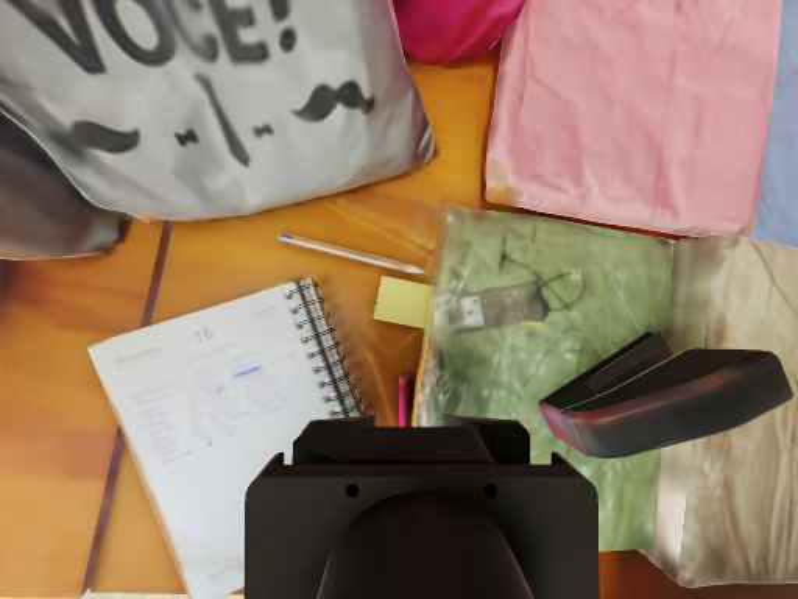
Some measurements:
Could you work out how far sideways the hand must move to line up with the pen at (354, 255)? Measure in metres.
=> 0.044 metres to the left
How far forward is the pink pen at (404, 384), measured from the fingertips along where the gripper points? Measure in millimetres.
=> ~42 millimetres
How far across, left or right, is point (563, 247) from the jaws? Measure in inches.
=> 5.5 inches to the right
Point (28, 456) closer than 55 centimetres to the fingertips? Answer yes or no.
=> Yes
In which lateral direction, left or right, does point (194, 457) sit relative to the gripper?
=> Left
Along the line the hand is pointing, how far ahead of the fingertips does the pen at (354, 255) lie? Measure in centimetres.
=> ~3.6 centimetres
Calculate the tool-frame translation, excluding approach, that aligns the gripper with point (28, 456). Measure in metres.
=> 0.275 metres to the left / 0.028 metres down
